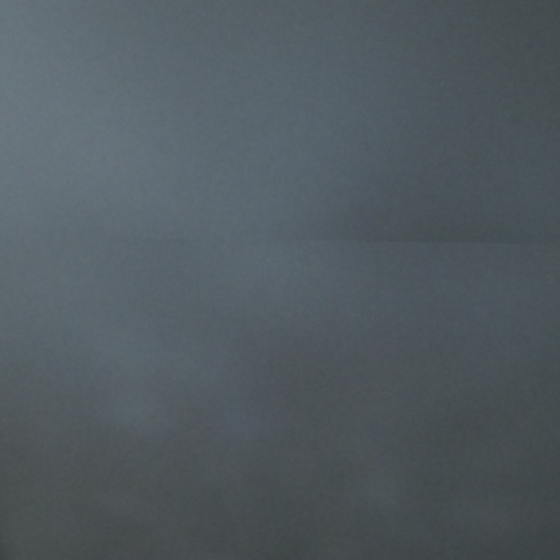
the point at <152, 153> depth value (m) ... 1.44
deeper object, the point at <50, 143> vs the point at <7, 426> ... point at <7, 426>
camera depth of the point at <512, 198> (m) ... 1.36
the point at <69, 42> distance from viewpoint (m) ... 1.36
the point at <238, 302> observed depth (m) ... 1.58
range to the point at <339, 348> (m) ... 1.59
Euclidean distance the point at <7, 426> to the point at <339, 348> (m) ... 0.71
